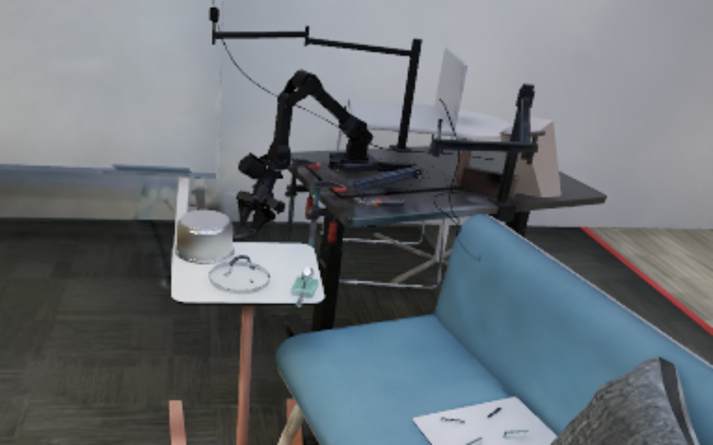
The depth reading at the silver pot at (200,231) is 1.83 m.
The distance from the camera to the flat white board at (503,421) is 1.63 m.
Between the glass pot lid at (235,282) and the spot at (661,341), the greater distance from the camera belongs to the glass pot lid at (235,282).
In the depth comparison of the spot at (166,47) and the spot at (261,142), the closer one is the spot at (166,47).
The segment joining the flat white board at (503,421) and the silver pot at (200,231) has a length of 0.93 m.
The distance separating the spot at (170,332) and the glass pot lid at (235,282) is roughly 1.00 m.
